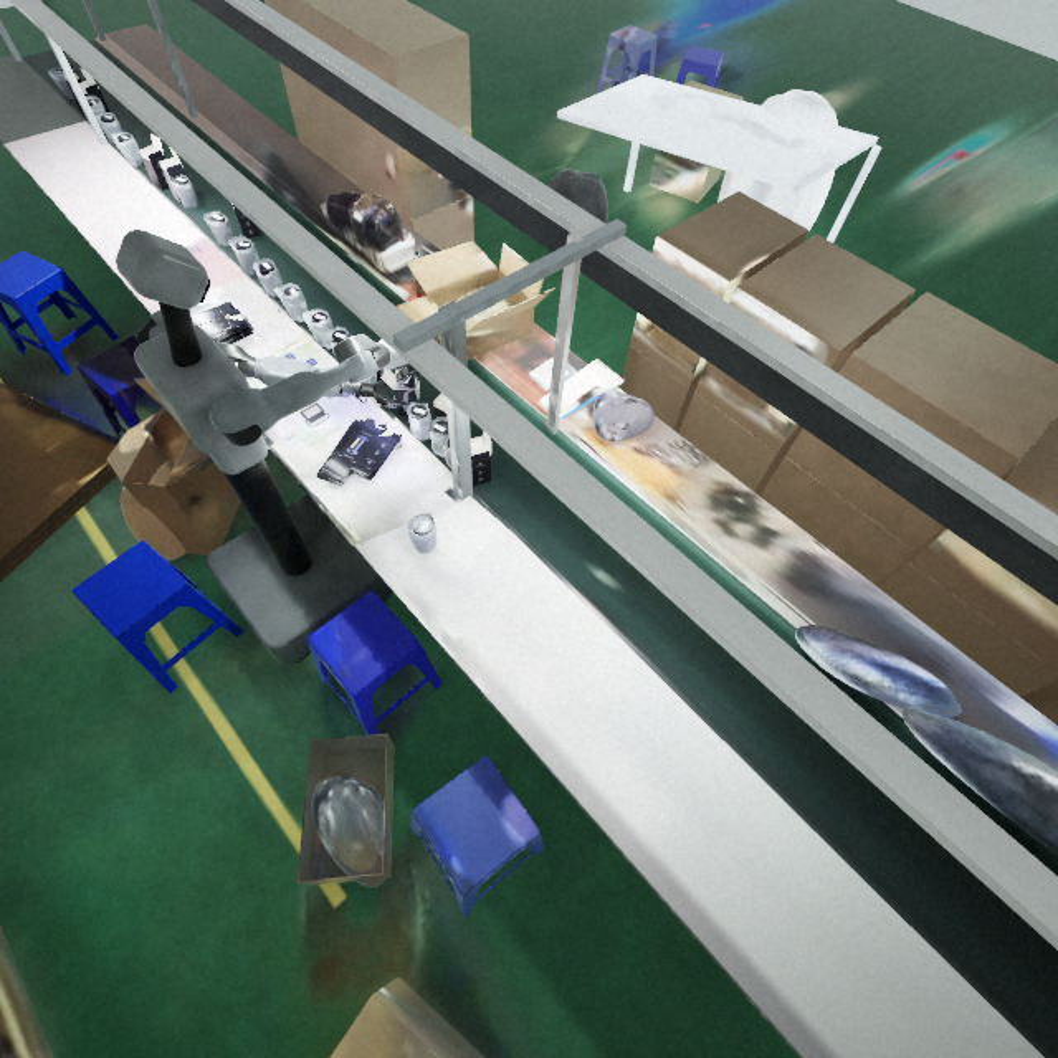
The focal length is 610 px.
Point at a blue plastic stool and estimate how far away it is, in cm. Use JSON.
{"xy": [349, 637], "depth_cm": 220.2}
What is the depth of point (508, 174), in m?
1.896
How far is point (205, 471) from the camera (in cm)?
268.1
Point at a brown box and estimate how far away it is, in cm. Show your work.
Location: (334, 837)
Endpoints: (304, 808), (393, 811)
Size in the image = √((393 - 304)² + (811 - 808)²) = 89 px
Real size ≈ 31.0 cm
Distance = focal length · real size / size in the image = 610 · 31.0 / 89 = 212.5 cm
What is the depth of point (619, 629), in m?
1.934
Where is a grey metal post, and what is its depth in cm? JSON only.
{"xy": [460, 443], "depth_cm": 188.8}
